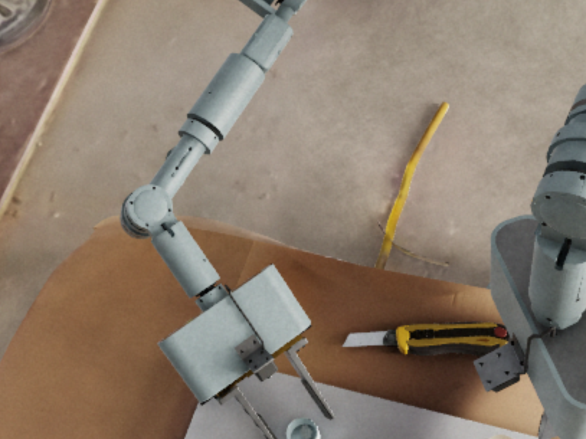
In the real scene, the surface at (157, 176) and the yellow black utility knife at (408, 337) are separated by 0.36 m, point to point.
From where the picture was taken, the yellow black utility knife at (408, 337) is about 1.19 m away.
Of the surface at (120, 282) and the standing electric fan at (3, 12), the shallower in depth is the surface at (120, 282).
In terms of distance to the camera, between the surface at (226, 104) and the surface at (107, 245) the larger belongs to the surface at (107, 245).
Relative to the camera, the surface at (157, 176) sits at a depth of 1.14 m.
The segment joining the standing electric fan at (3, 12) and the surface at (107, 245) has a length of 1.49 m.
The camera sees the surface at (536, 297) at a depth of 0.65 m.
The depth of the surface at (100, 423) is 1.23 m.
